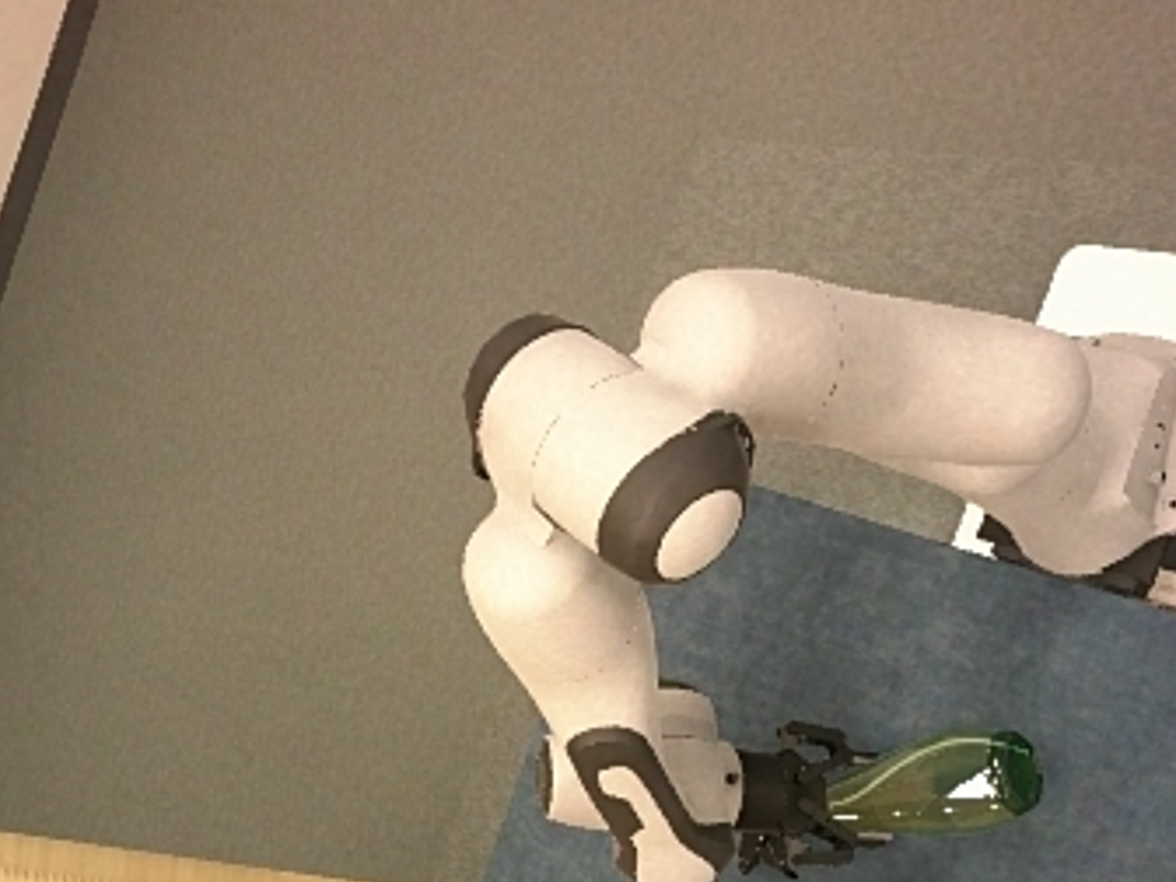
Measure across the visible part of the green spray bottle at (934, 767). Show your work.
Physical size: about 9.2 cm
Endpoints: (934, 731), (934, 835)
Size in pixels = 835 - 731 = 104 px
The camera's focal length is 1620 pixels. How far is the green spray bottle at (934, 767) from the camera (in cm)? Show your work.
Distance from the camera = focal length * physical size / size in pixels = 1620 * 9.2 / 104 = 143.3 cm
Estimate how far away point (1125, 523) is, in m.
1.387
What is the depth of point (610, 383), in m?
1.010
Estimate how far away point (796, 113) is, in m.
2.692
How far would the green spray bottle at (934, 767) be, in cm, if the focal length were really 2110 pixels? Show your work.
Distance from the camera = focal length * physical size / size in pixels = 2110 * 9.2 / 104 = 186.7 cm
